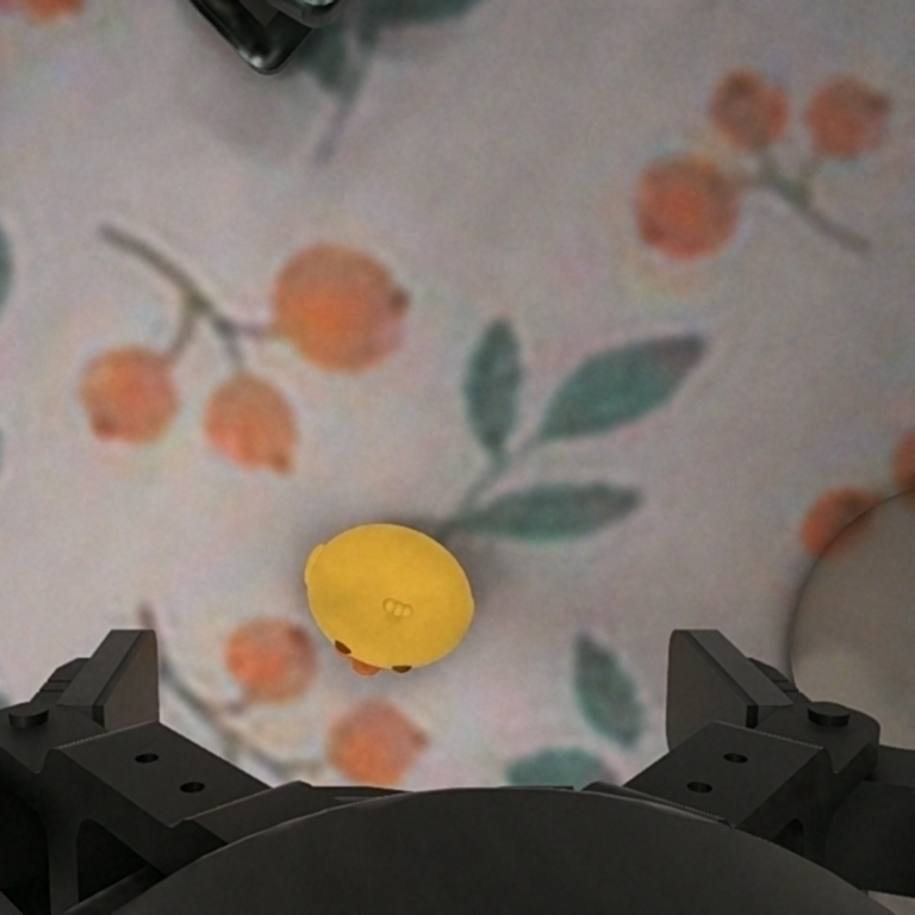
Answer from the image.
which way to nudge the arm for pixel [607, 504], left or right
Right
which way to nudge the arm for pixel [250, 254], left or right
Left
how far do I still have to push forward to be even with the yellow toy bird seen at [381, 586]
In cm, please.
~3.6 centimeters
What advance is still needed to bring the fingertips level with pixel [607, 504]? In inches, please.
~2.8 inches
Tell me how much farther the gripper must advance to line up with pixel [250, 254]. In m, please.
~0.069 meters
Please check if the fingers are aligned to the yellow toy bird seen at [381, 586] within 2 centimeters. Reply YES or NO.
YES
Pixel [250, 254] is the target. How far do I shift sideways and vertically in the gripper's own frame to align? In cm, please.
3.4 centimeters to the left, 7.4 centimeters up
